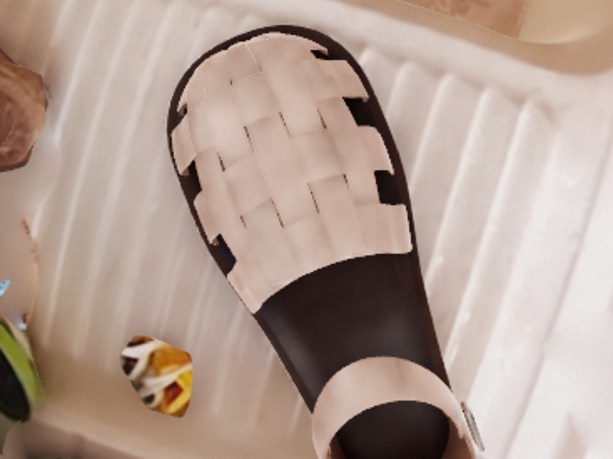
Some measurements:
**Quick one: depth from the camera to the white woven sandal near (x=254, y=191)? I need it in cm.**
It's 23.8 cm away.

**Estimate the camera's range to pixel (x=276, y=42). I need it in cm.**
Around 25.3 cm.

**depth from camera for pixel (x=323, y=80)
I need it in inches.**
It's 9.7 in away.

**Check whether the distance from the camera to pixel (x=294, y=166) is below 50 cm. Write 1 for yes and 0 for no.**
1

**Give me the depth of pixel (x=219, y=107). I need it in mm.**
Somewhere near 246 mm.

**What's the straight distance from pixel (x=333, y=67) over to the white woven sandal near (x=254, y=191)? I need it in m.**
Just about 0.064 m.

